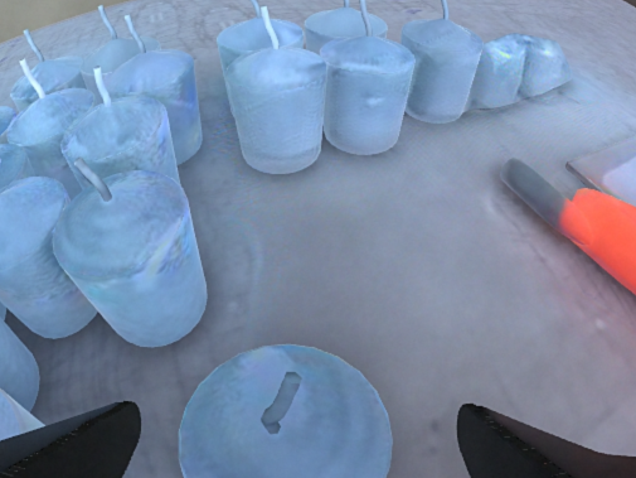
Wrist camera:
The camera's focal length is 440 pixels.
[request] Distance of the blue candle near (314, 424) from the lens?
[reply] 6.7 cm
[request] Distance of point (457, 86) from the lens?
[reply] 18.3 cm
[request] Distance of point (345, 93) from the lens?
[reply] 16.0 cm
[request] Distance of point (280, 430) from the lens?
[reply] 6.4 cm
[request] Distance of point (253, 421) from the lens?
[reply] 6.6 cm
